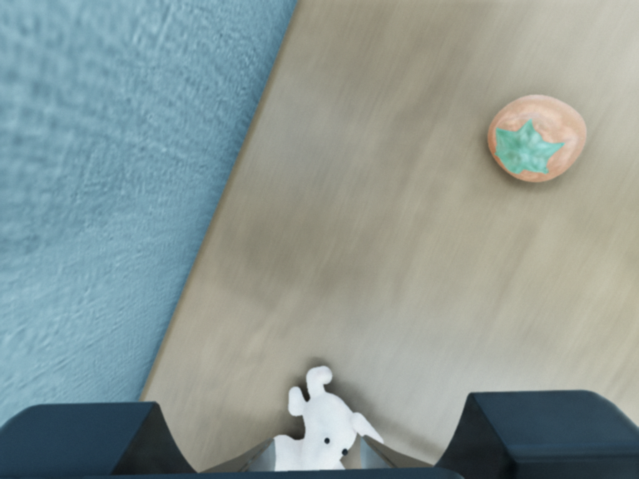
The toy fruit at <547, 145> to pixel <263, 42>, how far? Give it in cm. Number only.
16.4
What is the depth value of pixel <572, 463>? Give it in cm. Number only.
4.1
Please determine how far apart pixel <572, 463> and pixel <391, 155> are. Give it in cm. Number only.
18.2
When you look at this picture and think about how far things are from the camera, which would you say is nearer, the toy fruit at <547, 145> or pixel <391, 155>?
toy fruit at <547, 145>
Estimate the distance from the camera to pixel <301, 281>. Give it in cm. Number only.
21.8
In three-dimensional space, how far apart are pixel <492, 231> and pixel <203, 214>? Give it in cm. Number only.
18.0
Please compare pixel <380, 465> and pixel <263, 42> and say which is nearer to the camera.
pixel <380, 465>
Is pixel <203, 214> in excess of 40 cm from the lens?
Nope.
